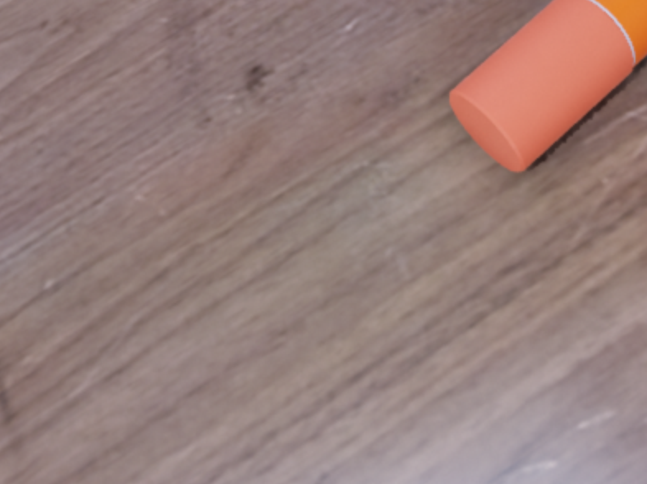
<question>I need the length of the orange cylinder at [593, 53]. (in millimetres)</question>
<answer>41</answer>
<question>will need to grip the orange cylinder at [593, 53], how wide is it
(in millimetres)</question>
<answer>24</answer>
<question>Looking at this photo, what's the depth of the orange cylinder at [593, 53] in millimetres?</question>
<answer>146</answer>
